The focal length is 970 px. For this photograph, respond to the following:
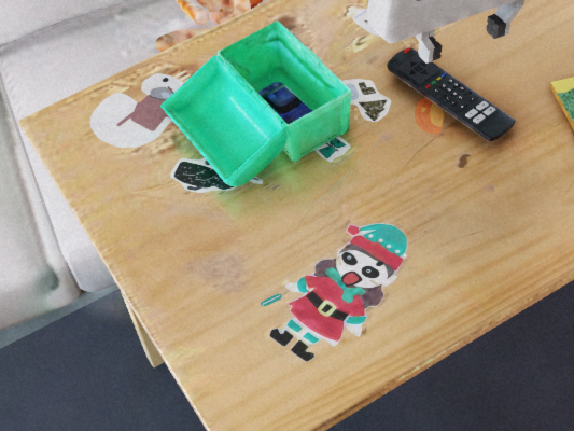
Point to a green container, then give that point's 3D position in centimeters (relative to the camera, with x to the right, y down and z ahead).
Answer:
[249,122], at (-3.9, -9.6, 99.7)

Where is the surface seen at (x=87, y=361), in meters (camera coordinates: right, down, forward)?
(-0.297, 0.217, 1.442)

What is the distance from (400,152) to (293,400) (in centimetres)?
29.4

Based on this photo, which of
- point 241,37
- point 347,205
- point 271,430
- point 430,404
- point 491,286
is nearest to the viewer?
point 271,430

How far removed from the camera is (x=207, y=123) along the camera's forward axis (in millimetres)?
1019

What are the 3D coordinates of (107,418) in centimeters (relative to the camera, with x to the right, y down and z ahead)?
(-25.6, 28.9, 137.9)

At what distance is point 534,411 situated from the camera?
4.320ft

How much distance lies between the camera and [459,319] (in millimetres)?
854

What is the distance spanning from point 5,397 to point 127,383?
18.2 centimetres

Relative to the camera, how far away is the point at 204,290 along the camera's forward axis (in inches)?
35.57

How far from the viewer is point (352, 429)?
4.358 feet

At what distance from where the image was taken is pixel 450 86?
1011mm

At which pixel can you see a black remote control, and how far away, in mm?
[431,80], 1019 mm

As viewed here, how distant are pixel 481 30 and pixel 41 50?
44.28 inches

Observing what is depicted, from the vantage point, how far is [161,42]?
1.852 m

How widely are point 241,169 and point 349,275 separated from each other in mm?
152

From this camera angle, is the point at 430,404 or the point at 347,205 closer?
the point at 347,205

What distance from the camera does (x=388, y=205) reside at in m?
0.943

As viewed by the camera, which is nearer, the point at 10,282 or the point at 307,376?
the point at 307,376
